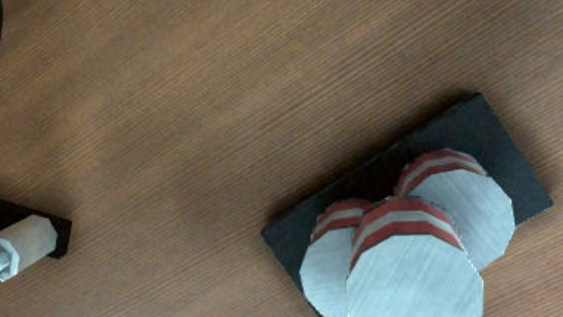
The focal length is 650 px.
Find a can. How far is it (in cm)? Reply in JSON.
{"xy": [395, 277], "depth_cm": 20.1}
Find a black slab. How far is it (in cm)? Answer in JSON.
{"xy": [467, 123], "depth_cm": 28.7}
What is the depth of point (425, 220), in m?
0.216
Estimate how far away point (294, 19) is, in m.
0.305
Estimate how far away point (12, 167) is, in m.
0.359
